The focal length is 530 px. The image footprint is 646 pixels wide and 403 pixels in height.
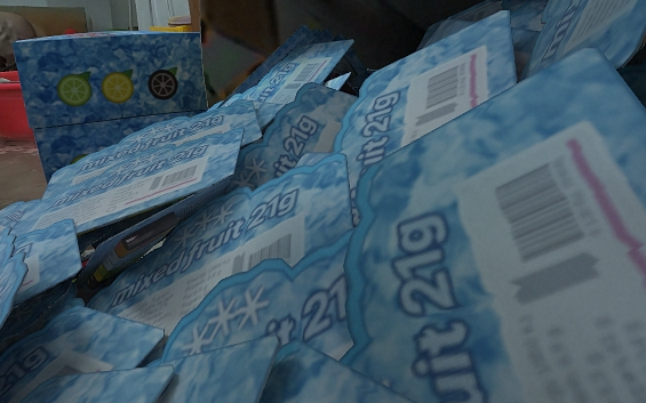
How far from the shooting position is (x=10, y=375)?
19.5cm

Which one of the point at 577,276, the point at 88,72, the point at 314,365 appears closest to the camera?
the point at 577,276

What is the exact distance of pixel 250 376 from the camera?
0.121 metres

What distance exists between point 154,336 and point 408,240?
0.110 metres

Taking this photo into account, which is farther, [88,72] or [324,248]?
[88,72]

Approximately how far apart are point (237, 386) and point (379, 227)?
49mm

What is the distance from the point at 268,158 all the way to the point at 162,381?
181 mm

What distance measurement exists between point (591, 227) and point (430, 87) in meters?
0.107

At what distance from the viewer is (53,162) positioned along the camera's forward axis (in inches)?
22.39

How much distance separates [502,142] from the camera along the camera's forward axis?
0.119 meters

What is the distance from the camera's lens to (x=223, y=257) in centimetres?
20.2

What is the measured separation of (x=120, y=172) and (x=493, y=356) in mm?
269

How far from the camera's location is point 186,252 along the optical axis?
222mm

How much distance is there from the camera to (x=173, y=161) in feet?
0.980

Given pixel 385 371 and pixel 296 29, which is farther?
pixel 296 29

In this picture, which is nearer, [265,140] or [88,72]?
[265,140]

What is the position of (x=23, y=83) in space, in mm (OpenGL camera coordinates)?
(-306, 120, -533)

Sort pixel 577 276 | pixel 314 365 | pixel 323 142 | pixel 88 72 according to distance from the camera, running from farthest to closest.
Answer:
pixel 88 72
pixel 323 142
pixel 314 365
pixel 577 276

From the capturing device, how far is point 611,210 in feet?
0.320

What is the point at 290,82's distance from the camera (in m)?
0.379

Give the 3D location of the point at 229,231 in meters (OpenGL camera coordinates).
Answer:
(-0.038, -0.012, -0.212)

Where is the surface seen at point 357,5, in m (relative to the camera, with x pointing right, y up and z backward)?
(0.029, 0.167, -0.449)

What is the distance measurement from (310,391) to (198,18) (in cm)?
105.5
